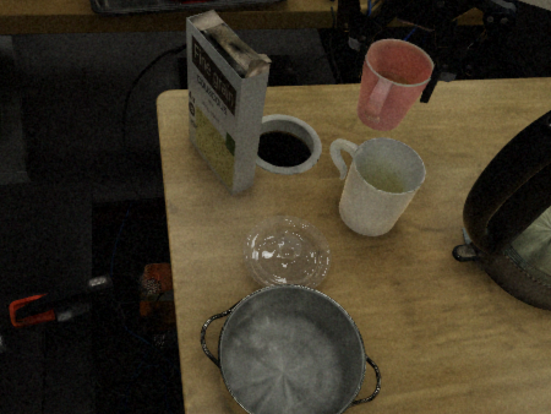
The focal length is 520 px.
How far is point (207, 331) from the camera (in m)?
0.483
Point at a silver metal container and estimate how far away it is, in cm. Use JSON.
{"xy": [282, 331], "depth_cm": 49.0}
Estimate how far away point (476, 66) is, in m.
0.428
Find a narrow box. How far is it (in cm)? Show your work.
Position in the image: (224, 125)
Endpoints: (228, 27), (232, 194)
Apparent span = sqrt((232 - 228)^2 + (194 - 27)^2) = 167 px
Actual span ≈ 17.4 cm
Depth = focal length * actual span / apparent span = 520 * 17.4 / 167 = 54.2 cm
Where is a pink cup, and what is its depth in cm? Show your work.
Position in the image: (391, 83)
Endpoints: (366, 124), (411, 43)
Apparent span = sqrt((411 - 366)^2 + (124 - 43)^2) = 93 px
Actual span ≈ 8.3 cm
Depth = focal length * actual span / apparent span = 520 * 8.3 / 93 = 46.4 cm
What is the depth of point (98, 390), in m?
1.155
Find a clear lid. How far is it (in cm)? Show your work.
Position in the image: (274, 250)
Endpoints: (242, 250), (330, 253)
Apparent span = sqrt((330 - 242)^2 + (253 - 250)^2) = 88 px
Actual span ≈ 8.8 cm
Depth = focal length * actual span / apparent span = 520 * 8.8 / 88 = 52.0 cm
